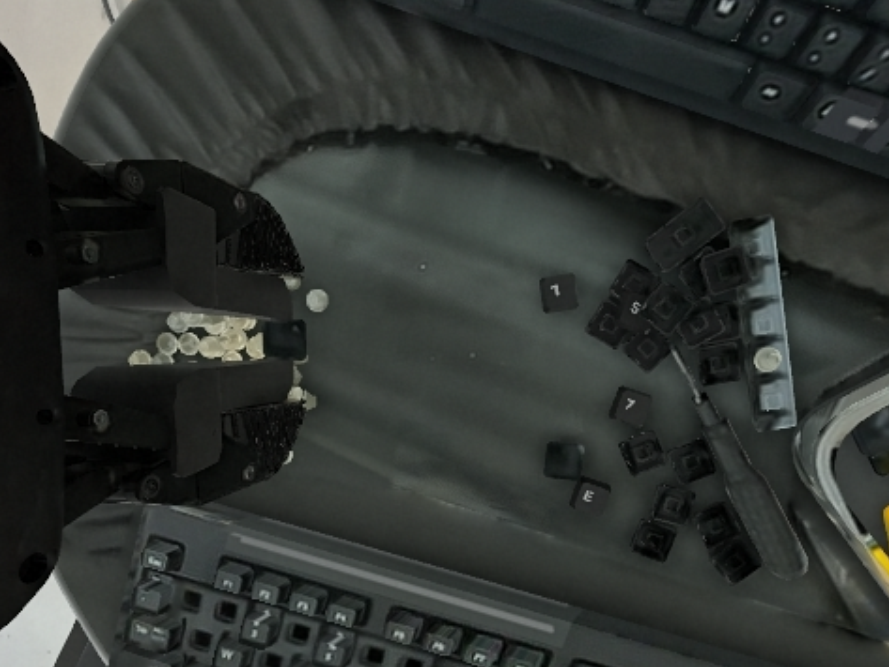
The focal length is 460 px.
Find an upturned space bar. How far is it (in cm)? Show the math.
Location: (754, 303)
Endpoints: (749, 218), (776, 429)
Apparent size = sqrt((776 - 749)**2 + (429 - 218)**2) = 213 px
Real size ~ 9.5 cm
Distance = focal length * real size / apparent size = 460 * 9.5 / 213 = 20.5 cm
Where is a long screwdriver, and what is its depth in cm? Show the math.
Location: (750, 493)
Endpoints: (671, 342), (795, 578)
Apparent size = sqrt((795 - 671)**2 + (578 - 342)**2) = 267 px
Real size ~ 11.7 cm
Distance = focal length * real size / apparent size = 460 * 11.7 / 267 = 20.2 cm
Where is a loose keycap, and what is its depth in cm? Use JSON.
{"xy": [671, 312], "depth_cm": 19.4}
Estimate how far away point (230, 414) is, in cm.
13.5
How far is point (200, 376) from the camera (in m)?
0.121
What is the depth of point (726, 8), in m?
0.163
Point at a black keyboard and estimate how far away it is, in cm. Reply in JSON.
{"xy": [352, 649], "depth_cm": 22.7}
